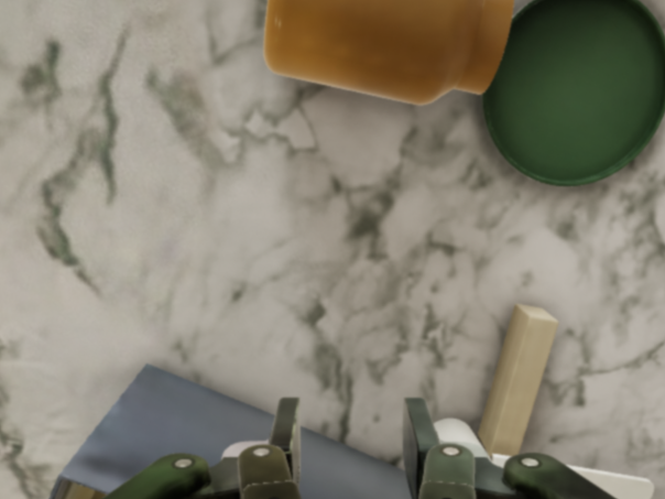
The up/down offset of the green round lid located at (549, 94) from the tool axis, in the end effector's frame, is 4.2 inches up.
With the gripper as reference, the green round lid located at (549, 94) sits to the right.
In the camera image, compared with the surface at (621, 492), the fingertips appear higher.
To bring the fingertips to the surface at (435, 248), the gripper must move 1.7 inches right, 1.4 inches up and 5.1 inches forward.
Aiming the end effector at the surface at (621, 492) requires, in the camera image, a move down.
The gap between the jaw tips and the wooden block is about 5.4 inches.
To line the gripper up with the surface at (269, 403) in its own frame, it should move 1.7 inches left and 1.8 inches down.
